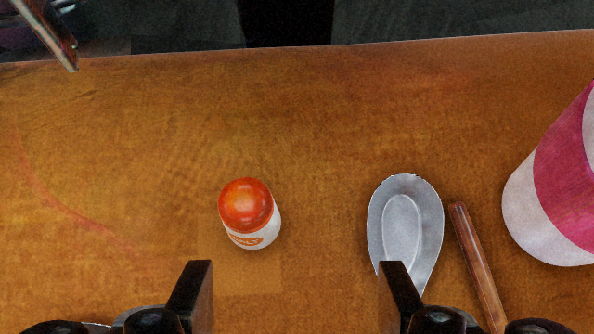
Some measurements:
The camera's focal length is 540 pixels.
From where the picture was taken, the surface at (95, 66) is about forty centimetres away.
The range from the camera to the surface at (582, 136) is twenty-one centimetres.
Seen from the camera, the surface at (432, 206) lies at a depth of thirty-one centimetres.
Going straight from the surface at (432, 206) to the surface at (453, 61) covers thirteen centimetres.
